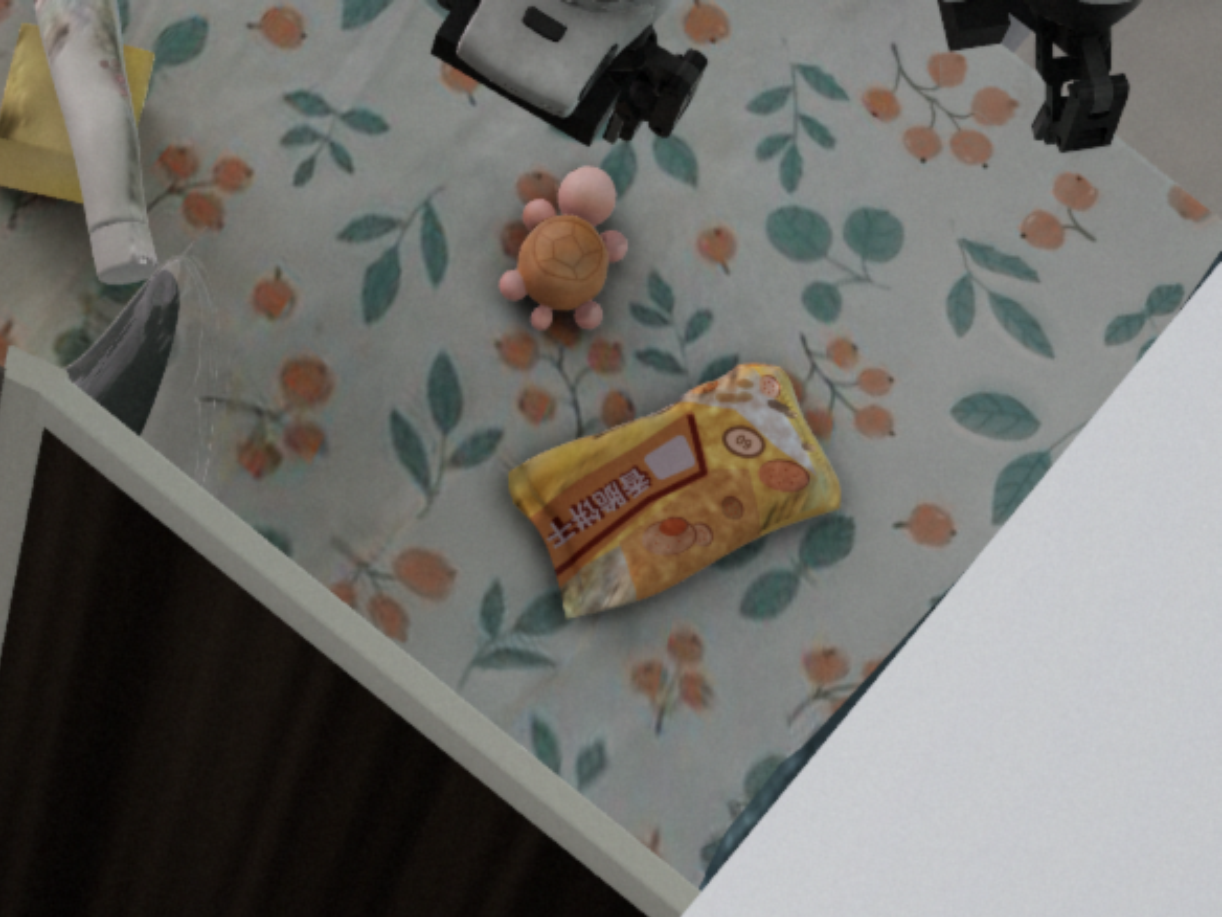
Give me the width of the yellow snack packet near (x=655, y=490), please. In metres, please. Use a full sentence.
The estimated width of the yellow snack packet near (x=655, y=490) is 0.09 meters.
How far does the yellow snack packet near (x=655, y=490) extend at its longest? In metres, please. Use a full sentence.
The length of the yellow snack packet near (x=655, y=490) is about 0.15 meters.
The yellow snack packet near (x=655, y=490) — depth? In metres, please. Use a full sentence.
Seen from the camera, the yellow snack packet near (x=655, y=490) lies at a depth of 3.66 meters.
